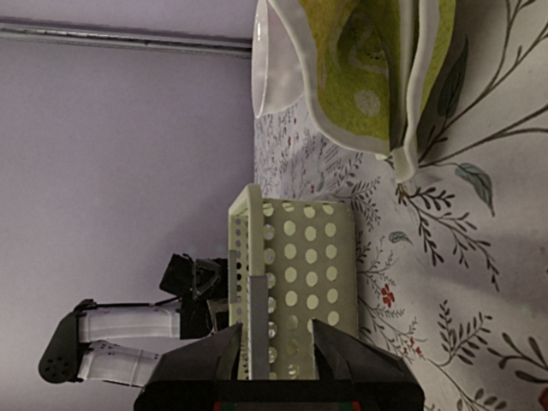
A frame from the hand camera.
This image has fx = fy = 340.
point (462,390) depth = 0.146m
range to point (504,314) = 0.125m
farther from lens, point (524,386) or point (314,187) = point (314,187)
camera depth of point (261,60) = 0.393m
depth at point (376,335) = 0.223m
